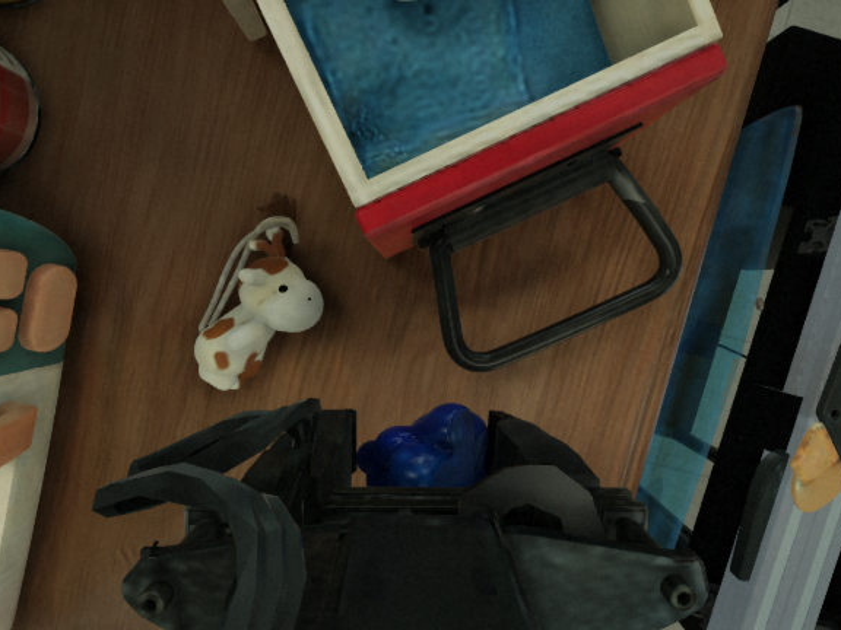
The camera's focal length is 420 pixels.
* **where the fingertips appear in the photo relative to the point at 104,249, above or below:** Below.
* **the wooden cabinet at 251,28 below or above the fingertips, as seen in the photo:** Above.
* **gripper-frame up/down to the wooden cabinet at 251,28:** 162 mm up.
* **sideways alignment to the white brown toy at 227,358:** 83 mm left.
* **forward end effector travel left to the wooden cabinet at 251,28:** 57 mm.
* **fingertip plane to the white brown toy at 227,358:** 42 mm.
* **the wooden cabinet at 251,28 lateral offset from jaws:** 74 mm left.
